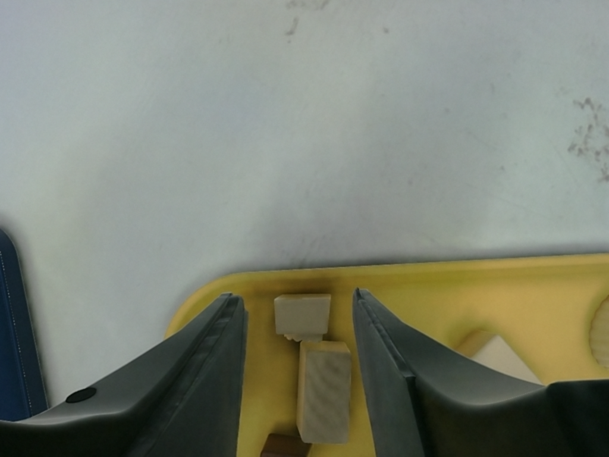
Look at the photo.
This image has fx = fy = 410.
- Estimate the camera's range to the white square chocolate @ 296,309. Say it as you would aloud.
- Fifteen centimetres.
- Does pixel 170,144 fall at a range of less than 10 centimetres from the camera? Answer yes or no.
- No.
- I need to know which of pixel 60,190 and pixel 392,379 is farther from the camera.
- Pixel 60,190.
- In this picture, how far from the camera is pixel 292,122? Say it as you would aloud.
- Nineteen centimetres.
